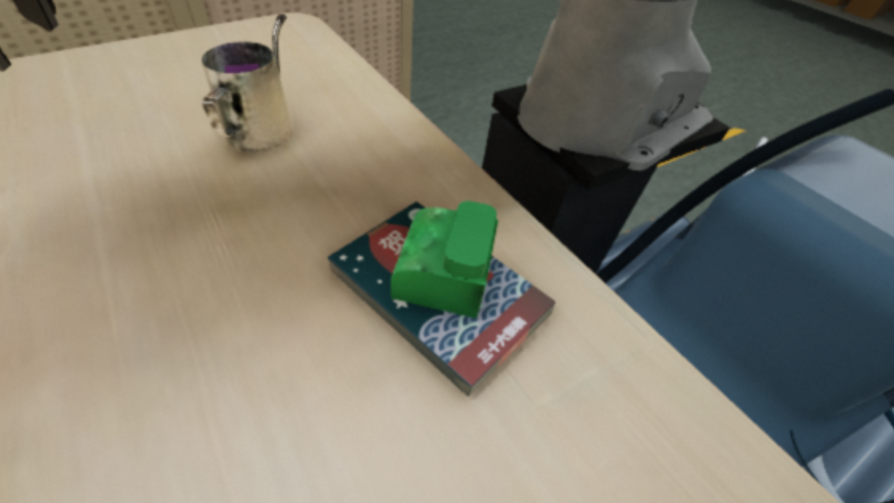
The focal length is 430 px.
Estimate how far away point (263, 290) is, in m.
0.329
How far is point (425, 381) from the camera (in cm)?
28.8
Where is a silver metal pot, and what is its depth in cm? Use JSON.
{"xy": [244, 105], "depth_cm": 39.7}
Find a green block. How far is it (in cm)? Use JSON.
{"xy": [428, 255], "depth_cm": 28.3}
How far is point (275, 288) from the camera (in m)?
0.330
